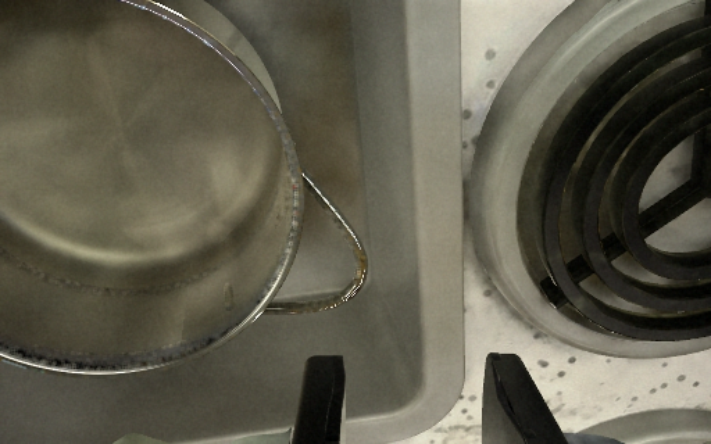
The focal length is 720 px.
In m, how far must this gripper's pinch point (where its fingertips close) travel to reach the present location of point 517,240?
0.086

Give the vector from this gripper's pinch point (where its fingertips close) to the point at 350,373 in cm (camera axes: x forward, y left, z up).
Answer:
(12.8, 1.3, -2.2)

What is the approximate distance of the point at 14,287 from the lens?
0.838ft

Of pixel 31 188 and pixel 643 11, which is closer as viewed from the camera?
pixel 643 11

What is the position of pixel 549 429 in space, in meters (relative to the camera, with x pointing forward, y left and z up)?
(0.109, -0.029, -0.031)

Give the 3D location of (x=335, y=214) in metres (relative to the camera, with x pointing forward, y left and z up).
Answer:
(0.226, 0.006, 0.002)

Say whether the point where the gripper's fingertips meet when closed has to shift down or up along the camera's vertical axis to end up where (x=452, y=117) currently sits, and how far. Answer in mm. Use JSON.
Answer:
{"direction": "up", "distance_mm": 64}

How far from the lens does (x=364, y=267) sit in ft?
0.764

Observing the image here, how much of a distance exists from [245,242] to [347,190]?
0.046 meters

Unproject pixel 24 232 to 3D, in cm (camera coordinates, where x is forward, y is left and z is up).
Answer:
(27.5, 12.6, -0.4)

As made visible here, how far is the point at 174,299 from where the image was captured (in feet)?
0.884

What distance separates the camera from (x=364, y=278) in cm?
23.5

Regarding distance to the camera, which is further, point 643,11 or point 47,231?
point 47,231

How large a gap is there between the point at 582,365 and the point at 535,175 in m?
0.084

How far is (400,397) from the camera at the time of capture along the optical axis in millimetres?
258

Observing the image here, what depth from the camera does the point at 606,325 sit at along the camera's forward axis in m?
0.225

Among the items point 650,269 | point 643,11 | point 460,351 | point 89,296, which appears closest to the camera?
point 643,11

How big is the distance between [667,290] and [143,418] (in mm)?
184

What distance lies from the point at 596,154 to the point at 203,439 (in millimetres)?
161

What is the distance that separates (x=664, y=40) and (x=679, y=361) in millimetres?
129

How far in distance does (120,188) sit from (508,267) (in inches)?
5.87

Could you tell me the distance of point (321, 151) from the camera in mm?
278

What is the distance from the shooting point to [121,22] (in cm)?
24.5

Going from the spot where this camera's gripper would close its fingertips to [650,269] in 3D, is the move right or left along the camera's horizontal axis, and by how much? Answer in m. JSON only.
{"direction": "right", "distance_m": 0.077}

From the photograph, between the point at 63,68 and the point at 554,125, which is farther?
the point at 63,68

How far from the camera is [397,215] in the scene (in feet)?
0.783

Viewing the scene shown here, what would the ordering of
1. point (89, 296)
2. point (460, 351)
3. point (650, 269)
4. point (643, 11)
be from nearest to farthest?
point (643, 11), point (650, 269), point (460, 351), point (89, 296)
